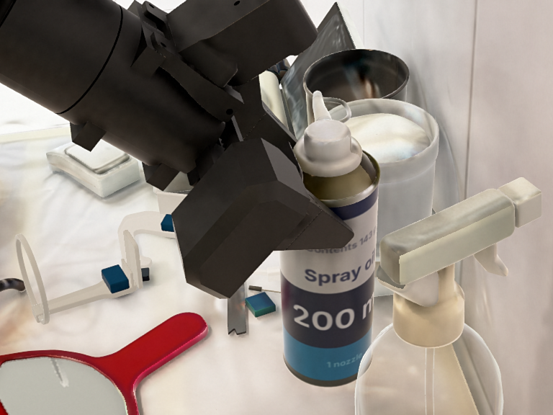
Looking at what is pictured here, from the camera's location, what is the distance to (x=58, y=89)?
43.9 cm

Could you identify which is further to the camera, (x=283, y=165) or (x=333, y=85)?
(x=333, y=85)

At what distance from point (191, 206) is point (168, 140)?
0.038 meters

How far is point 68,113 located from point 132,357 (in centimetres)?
24.7

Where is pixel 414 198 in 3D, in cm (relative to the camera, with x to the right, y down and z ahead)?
(8.7, -0.6, 65.0)

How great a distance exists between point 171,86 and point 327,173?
0.315 feet

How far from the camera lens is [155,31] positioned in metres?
0.462

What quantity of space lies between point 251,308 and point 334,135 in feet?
0.694

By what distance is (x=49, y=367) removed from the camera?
0.656 m

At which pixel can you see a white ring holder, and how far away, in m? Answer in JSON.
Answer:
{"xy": [114, 285], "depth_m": 0.704}

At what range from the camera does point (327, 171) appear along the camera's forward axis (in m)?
0.506

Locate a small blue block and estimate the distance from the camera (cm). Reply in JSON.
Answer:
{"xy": [256, 306], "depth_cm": 68.7}

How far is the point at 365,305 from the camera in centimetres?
56.2

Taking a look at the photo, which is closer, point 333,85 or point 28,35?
point 28,35

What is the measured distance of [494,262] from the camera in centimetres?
45.2

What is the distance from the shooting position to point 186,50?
449 millimetres

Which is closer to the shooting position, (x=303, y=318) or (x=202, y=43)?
(x=202, y=43)

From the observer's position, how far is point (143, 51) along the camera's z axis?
441mm

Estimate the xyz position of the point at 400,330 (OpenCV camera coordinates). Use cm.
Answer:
(5.5, 5.4, 45.4)
